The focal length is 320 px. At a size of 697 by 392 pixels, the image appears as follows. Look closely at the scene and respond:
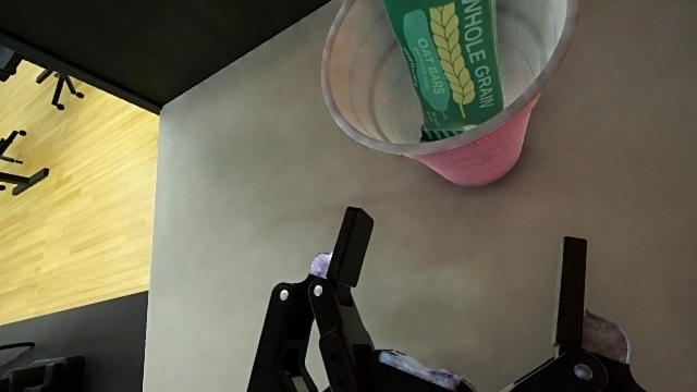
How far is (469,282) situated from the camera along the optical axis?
0.202 metres

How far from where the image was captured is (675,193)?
0.165 m

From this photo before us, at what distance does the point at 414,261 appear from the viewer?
222 mm

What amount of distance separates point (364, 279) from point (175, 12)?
307 mm

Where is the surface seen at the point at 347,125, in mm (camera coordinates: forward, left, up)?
(127, 0, 28)

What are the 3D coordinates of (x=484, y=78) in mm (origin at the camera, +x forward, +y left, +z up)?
(145, -61, 53)

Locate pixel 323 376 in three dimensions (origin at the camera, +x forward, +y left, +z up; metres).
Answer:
(0.236, 0.018, -0.132)

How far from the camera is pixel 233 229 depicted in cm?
31.5

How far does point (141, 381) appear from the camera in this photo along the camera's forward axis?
40.7cm

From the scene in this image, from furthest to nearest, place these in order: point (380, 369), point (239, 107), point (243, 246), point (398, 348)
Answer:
point (239, 107)
point (243, 246)
point (398, 348)
point (380, 369)

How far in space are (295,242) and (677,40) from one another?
27.8 cm

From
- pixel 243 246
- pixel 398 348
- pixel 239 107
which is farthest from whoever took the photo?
pixel 239 107

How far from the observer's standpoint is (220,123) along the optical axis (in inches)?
14.31

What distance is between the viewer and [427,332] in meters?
0.208

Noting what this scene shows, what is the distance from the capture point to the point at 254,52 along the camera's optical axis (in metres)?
0.362

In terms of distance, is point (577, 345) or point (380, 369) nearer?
point (577, 345)

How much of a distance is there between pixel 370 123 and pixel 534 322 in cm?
14.4

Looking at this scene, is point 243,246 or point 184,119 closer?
point 243,246

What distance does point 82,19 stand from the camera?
0.304 metres

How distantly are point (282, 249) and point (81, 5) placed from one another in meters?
0.288

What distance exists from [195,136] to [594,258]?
1.282ft

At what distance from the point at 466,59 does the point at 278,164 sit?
20.7cm

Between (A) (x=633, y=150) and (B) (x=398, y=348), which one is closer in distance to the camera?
(A) (x=633, y=150)
